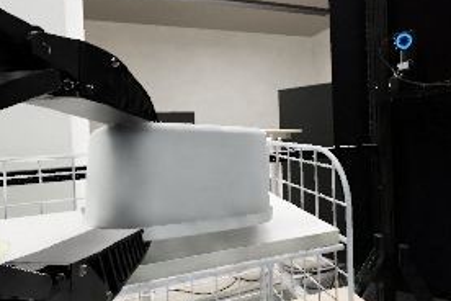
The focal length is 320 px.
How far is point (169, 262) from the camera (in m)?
0.175
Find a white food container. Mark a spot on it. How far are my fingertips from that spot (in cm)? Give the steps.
Where the fingertips would meet: pixel (139, 172), depth ≈ 18.1 cm
White food container: pixel (128, 187), depth ≈ 16.1 cm
Ahead = object depth - fingertip depth = 16.1 - 18.1 = -2.0 cm
Right of the fingertips ≈ 0.2 cm
Down from the fingertips ≈ 0.5 cm
Straight-line distance = √(ahead² + right² + down²) = √((-2.0)² + 0.2² + 0.5²) = 2.1 cm
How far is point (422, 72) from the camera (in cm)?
121.9
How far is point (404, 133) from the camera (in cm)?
136.3
